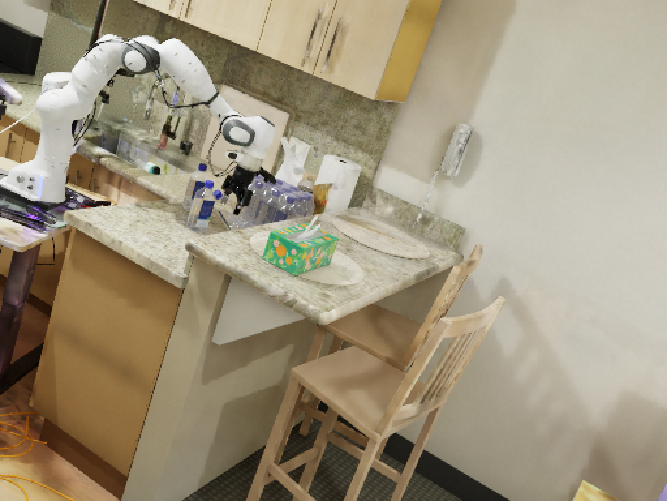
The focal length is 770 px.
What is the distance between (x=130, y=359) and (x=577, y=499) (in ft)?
5.277

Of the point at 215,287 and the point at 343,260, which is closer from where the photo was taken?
the point at 215,287

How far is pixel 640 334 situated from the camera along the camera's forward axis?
286.6 cm

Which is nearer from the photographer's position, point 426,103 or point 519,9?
point 519,9

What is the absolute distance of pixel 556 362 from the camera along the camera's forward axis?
3022 mm

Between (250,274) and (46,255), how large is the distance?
158.9cm

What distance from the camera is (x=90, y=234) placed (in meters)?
2.447

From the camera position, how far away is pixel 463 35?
119.00 inches

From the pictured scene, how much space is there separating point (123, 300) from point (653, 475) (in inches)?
80.44

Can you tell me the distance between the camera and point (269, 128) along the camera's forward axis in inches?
104.68

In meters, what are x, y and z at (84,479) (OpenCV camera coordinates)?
(-0.847, 0.776, 2.628)

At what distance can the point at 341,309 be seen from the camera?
2.172 m

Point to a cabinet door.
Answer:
(348, 43)

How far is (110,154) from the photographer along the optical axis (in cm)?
320.2

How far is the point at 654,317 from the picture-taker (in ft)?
9.302

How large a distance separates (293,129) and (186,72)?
0.910 meters

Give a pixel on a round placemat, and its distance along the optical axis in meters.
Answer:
(388,242), 2.921 meters

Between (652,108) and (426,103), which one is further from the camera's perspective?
(426,103)

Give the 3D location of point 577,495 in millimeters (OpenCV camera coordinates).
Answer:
(863, 863, 2737)

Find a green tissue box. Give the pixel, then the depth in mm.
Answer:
(317,255), 2330 mm

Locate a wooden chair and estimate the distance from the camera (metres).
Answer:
[370,397], 2.396 metres
